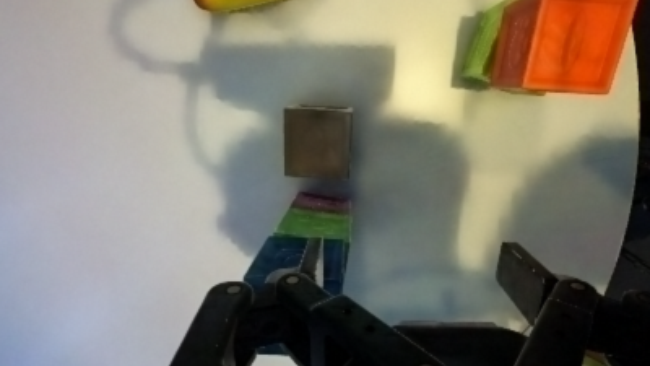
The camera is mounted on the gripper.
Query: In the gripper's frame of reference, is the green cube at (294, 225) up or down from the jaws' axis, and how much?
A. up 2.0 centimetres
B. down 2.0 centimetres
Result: B.
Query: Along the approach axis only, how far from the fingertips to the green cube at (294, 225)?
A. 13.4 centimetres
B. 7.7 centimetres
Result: B.
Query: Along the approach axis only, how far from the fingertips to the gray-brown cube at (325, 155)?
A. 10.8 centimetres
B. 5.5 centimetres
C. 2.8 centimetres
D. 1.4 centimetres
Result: A.
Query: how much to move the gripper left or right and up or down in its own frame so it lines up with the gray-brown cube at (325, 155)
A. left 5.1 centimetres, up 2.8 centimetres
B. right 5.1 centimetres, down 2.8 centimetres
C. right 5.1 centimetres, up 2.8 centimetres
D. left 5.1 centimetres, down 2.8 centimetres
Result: A.
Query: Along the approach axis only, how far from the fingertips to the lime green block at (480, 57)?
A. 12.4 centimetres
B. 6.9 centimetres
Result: A.
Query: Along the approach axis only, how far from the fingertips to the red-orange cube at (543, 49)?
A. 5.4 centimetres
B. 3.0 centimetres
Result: A.
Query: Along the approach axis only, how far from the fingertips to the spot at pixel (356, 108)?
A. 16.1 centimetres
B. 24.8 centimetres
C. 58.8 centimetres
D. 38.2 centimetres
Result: A.
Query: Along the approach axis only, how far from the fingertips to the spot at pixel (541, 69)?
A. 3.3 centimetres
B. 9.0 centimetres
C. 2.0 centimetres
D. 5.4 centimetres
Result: D.
